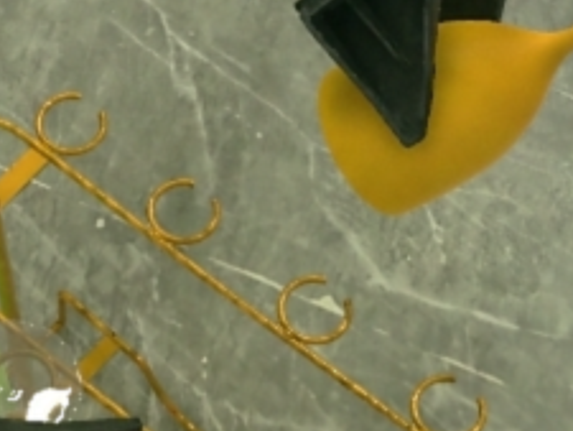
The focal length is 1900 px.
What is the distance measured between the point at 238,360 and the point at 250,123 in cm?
18.0

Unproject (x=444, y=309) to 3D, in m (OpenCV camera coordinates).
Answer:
(0.104, 0.062, 1.258)

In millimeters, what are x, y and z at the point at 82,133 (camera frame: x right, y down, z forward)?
(-140, -56, 1305)

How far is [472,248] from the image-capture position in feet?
4.204

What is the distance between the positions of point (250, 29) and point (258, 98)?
5.8cm

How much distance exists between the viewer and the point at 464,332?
1251mm

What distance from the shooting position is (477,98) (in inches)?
35.32

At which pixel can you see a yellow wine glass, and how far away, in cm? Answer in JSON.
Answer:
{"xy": [467, 95], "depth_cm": 89.7}

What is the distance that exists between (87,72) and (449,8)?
0.416m

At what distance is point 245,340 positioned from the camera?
4.061 feet

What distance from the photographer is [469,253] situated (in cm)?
127.9

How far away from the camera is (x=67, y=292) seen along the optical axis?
1187mm

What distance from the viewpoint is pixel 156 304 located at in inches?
49.05

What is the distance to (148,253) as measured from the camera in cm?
126.4
